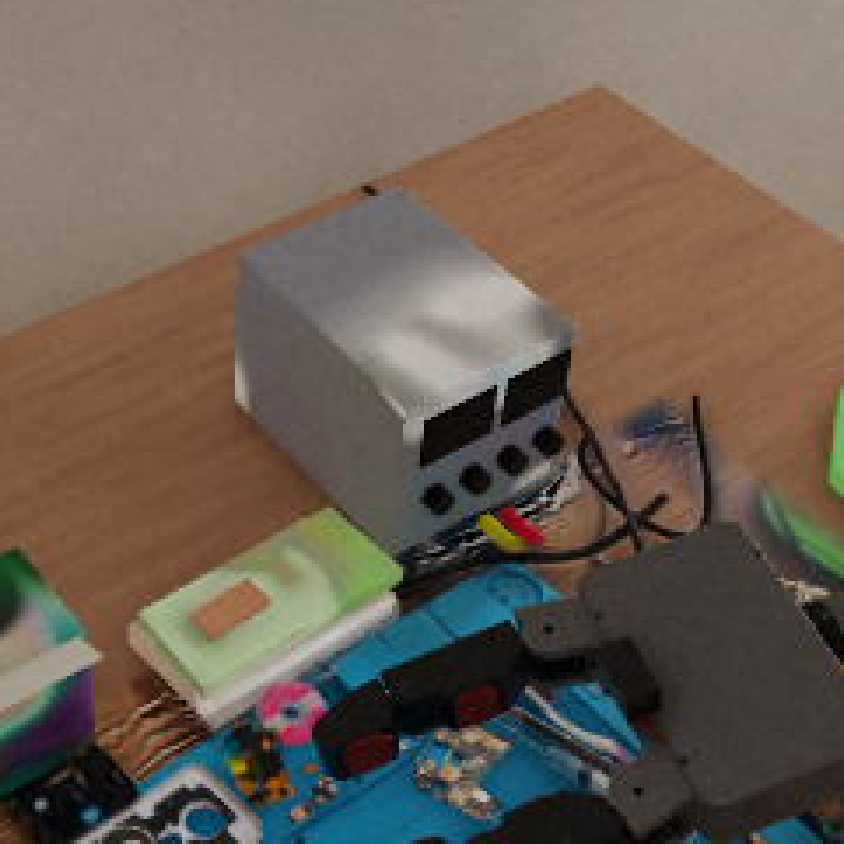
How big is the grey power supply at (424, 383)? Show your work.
Actual span: about 26.4 cm
Opposite edges: (278, 238), (527, 486)
Apparent span = sqrt((527 - 278)^2 + (486 - 238)^2) = 351 px
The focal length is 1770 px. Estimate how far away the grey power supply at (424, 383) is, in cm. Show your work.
Distance from the camera = focal length * actual span / apparent span = 1770 * 26.4 / 351 = 133.1 cm
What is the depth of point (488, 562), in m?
1.280
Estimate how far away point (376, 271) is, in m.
1.307
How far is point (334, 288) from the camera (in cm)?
129.2
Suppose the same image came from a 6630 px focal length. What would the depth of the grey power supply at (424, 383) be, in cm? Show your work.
Distance from the camera = focal length * actual span / apparent span = 6630 * 26.4 / 351 = 498.7 cm
